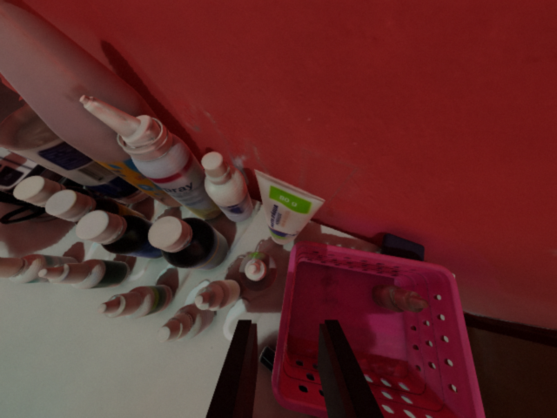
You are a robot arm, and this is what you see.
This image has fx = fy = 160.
the large dark bottle at (198, 255) z distance from camera (centimetres) = 15
depth to the white ointment tube at (289, 222) (centimetres) = 14
the white spray bottle nozzle at (129, 128) observed depth (centimetres) = 11
